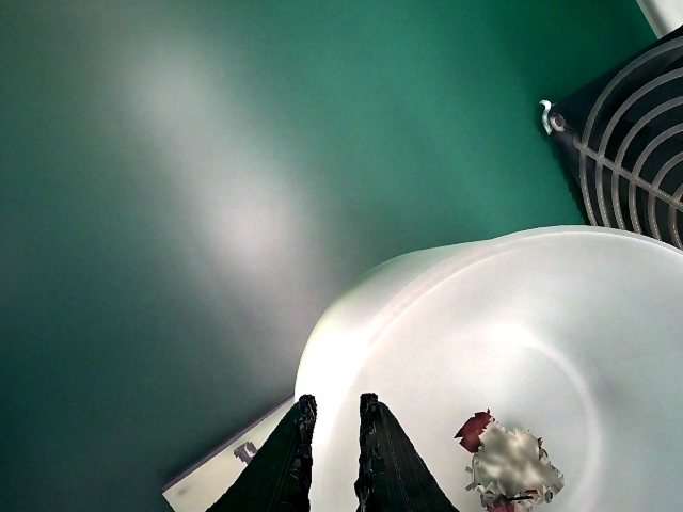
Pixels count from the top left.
### What's the z-distance of the spot at 106,332 from the camera?
17.3 centimetres.

### Would the crumpled scraps near 503,457 be more than 20 centimetres from the camera in this shot? Write 1 for yes and 0 for no.
0

### What is the depth value of the spot at 617,114?
15.0 centimetres.

